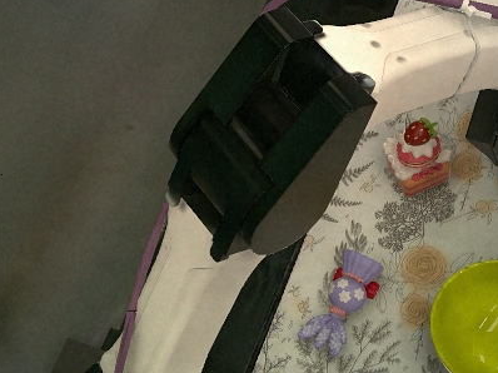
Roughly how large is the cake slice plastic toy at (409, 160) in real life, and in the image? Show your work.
Actual size ≈ 5.5 cm
Edges: (390, 169), (445, 144)
Size in the image = sqrt((445 - 390)^2 + (169 - 144)^2) = 60 px
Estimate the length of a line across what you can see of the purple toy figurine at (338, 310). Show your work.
Actual size ≈ 8.9 cm
Edges: (317, 349), (368, 258)
Size in the image = sqrt((368 - 317)^2 + (349 - 258)^2) = 104 px
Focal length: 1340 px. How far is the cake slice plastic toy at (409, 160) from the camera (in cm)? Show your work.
Depth = focal length * actual size / size in the image = 1340 * 5.5 / 60 = 122.8 cm
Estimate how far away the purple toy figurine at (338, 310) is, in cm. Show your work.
Depth = focal length * actual size / size in the image = 1340 * 8.9 / 104 = 114.7 cm
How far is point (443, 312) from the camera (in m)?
1.110
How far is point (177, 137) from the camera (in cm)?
84.6
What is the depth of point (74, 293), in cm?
120.8
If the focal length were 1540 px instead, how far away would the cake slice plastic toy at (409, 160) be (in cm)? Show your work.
Depth = focal length * actual size / size in the image = 1540 * 5.5 / 60 = 141.2 cm
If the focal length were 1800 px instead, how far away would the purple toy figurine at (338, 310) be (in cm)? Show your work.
Depth = focal length * actual size / size in the image = 1800 * 8.9 / 104 = 154.0 cm
